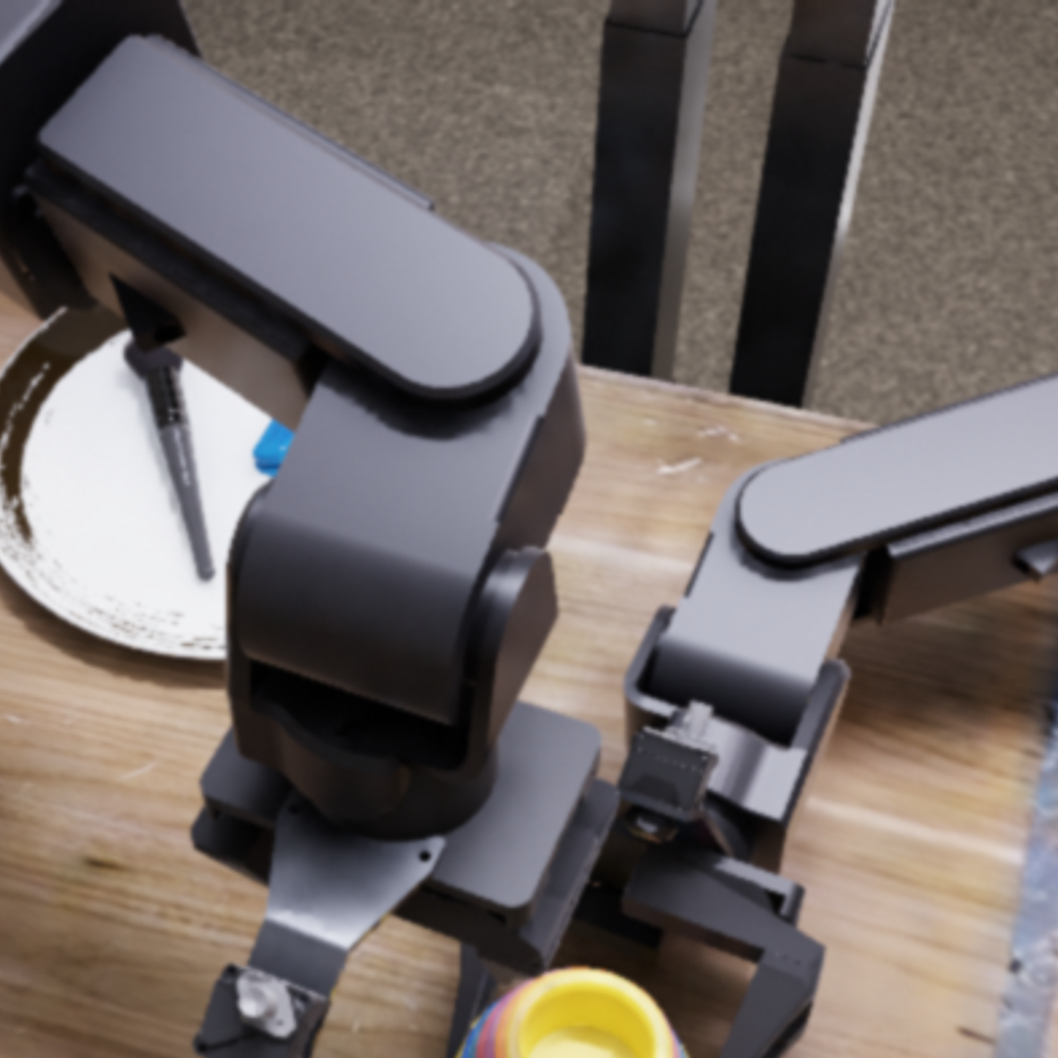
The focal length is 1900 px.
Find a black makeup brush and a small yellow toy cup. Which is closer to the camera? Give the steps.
Black makeup brush: at (149, 367), depth ≈ 91.6 cm
Small yellow toy cup: at (580, 1016), depth ≈ 66.9 cm
Compare the depths: 66.9 < 91.6
Closer: small yellow toy cup
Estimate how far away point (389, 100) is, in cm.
245.2
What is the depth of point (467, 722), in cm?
49.1
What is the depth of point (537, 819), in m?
0.530
